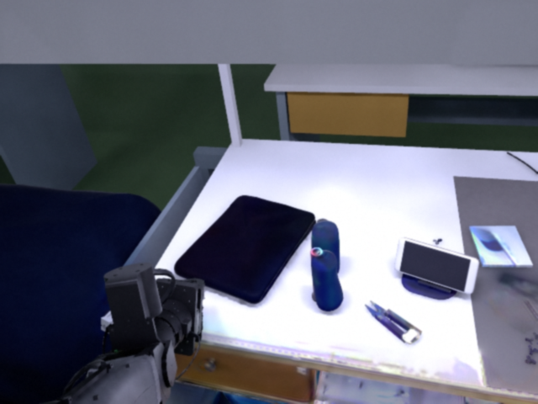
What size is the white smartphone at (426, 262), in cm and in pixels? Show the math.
Actual span: about 12.4 cm
Opposite edges: (396, 253), (476, 277)
Span in the image = sqrt((476 - 396)^2 + (277 - 253)^2) = 84 px
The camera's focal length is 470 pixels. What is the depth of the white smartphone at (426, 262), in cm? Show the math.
Distance from the camera = focal length * actual span / span in the image = 470 * 12.4 / 84 = 69.4 cm
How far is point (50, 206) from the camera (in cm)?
109.7
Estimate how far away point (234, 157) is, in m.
1.14
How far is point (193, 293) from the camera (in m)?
0.64
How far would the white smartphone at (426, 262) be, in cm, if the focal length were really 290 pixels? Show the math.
Distance from the camera = focal length * actual span / span in the image = 290 * 12.4 / 84 = 42.8 cm
